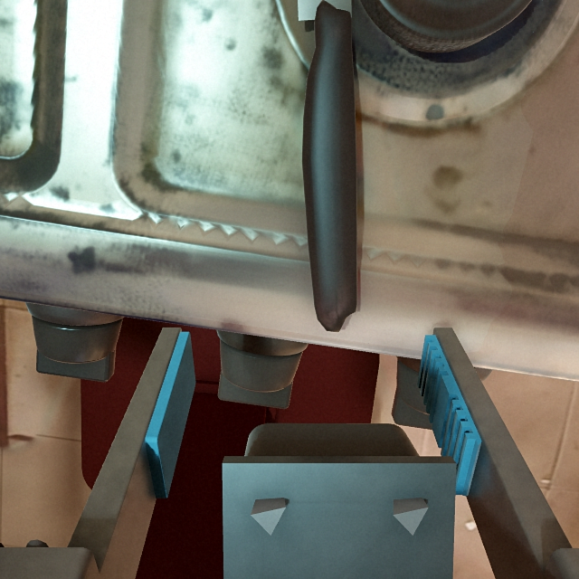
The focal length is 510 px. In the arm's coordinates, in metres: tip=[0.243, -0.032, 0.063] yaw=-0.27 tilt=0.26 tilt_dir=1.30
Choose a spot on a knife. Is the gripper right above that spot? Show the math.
Knife: at (320, 109)
Spot straight below the gripper: (303, 317)
Offset right in the picture ~ 0.005 m
Offset up in the picture ~ 0.080 m
Picture right, in the arm's axes = (cos(yaw), sin(yaw)) = (cos(-0.27), sin(-0.27)) = (0.964, -0.267)
Picture up, in the arm's axes = (-sin(yaw), cos(yaw)) = (0.267, 0.964)
Move = offset right * picture right + offset up * picture up = 0.005 * (0.964, -0.267) + 0.080 * (0.267, 0.964) = (0.026, 0.076) m
New position = tip + move = (0.243, -0.032) + (0.026, 0.076) = (0.269, 0.044) m
Distance to move = sqrt(0.026**2 + 0.076**2) = 0.080 m
Lined up (within 0.02 m)? 0.080 >= 0.02, so no
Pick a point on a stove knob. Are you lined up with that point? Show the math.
Stove knob: at (94, 353)
Spot straight below the gripper: (303, 317)
Offset right in the picture ~ -0.104 m
Offset up in the picture ~ -0.031 m
Picture right, in the arm's axes = (cos(yaw), sin(yaw)) = (cos(-0.27), sin(-0.27)) = (0.964, -0.267)
Picture up, in the arm's axes = (-sin(yaw), cos(yaw)) = (0.267, 0.964)
Move = offset right * picture right + offset up * picture up = -0.104 * (0.964, -0.267) + (-0.031) * (0.267, 0.964) = (-0.109, -0.002) m
New position = tip + move = (0.243, -0.032) + (-0.109, -0.002) = (0.134, -0.034) m
Distance to move = sqrt((-0.109)**2 + (-0.002)**2) = 0.109 m
Lined up (within 0.02 m)? 0.109 >= 0.02, so no
